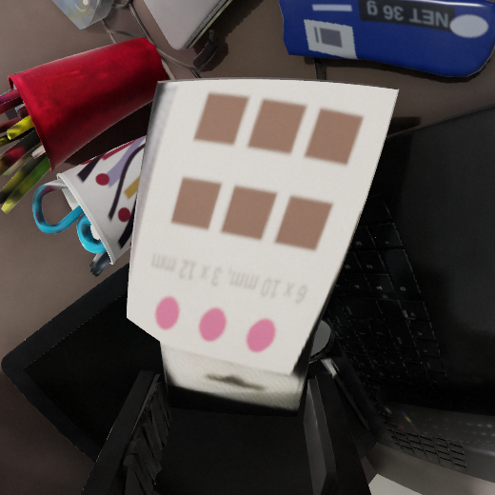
1. L/R offset to the red pen cup at (68,123) from the tips? Give it in m. Reply in plain English.
Should be 0.127 metres to the left.
2. Need to align with the blue snack wrapper at (438,44): what's my horizontal and vertical correction? Give it in m. Reply in plain English.
Shift it 0.077 metres to the right and 0.143 metres up.
3. Quick sanity check: is the teal scissors at (52,228) closer than 0.14 metres to the end effector tips?
No.
4. Is the gap between the fingertips and the black handheld gadget at (413,406) smaller than 0.3 metres?
Yes.
5. the depth at the red pen cup at (68,123)? Give it in m. Reply in plain English.
Roughly 0.200 metres from the viewpoint.
